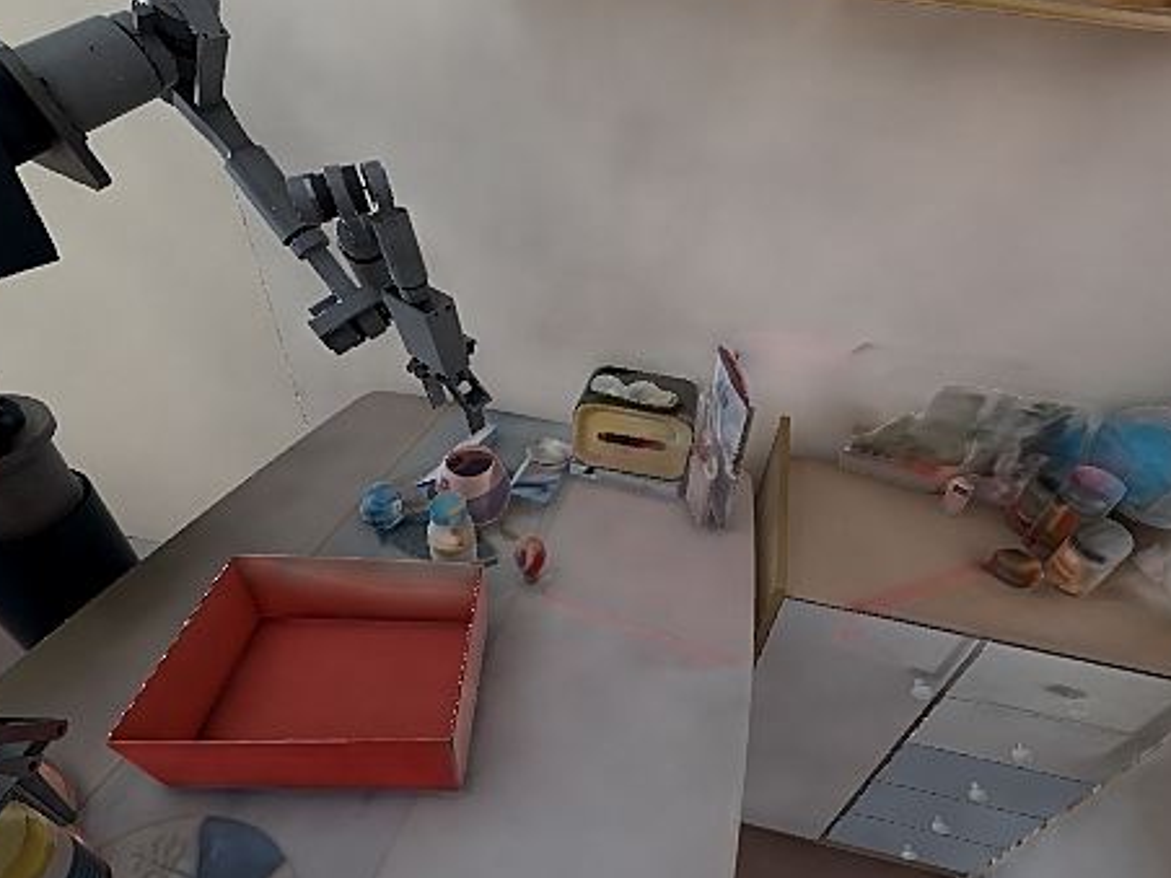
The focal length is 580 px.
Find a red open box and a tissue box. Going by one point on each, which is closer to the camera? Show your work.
Red open box: at (314, 690), depth ≈ 63.7 cm
Tissue box: at (687, 389), depth ≈ 93.0 cm
Depths: 63.7 < 93.0
Closer: red open box
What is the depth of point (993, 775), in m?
0.941
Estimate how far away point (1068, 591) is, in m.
0.825
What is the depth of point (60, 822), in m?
0.337
